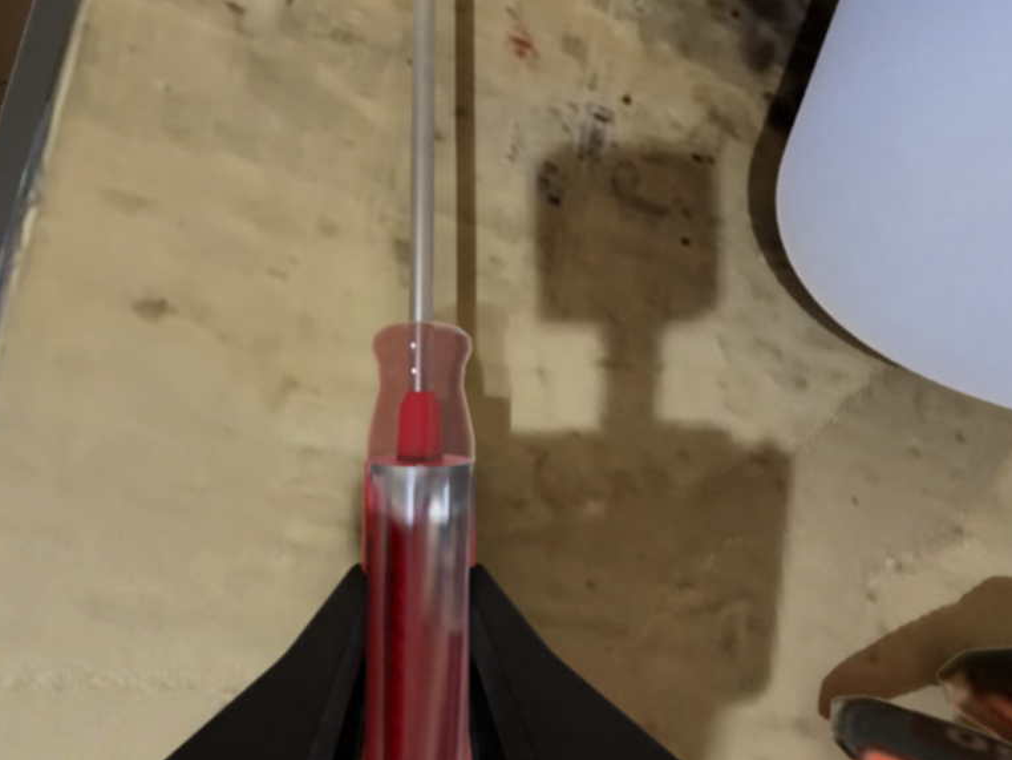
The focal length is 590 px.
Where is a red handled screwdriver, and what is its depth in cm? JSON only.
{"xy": [429, 374], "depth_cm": 9.9}
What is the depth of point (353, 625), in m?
0.081
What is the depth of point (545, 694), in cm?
6.4
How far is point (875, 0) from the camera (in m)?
0.110
